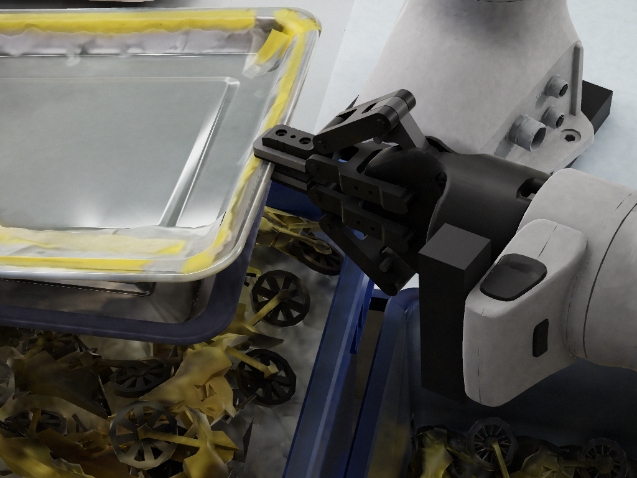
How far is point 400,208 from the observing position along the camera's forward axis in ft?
2.727

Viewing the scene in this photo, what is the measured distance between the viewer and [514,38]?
3.771ft

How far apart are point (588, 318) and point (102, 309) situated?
28.6 cm

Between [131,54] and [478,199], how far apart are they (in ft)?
1.053

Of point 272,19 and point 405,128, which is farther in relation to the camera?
point 272,19

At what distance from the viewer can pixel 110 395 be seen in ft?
3.196

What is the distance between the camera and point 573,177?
0.793m

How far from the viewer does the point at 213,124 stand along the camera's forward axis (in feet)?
3.132

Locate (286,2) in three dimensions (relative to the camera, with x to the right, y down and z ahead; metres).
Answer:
(-0.028, -0.207, 1.404)

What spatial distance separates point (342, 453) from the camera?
3.868ft

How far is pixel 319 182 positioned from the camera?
2.878 feet

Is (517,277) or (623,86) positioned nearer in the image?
(517,277)

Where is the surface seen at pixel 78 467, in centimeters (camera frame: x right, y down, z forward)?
(-13.0, 12.4, 86.9)

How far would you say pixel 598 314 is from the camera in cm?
76.0

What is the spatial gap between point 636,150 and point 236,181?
0.463 meters

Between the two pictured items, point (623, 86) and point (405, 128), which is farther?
point (623, 86)

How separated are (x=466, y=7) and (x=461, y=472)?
0.340m
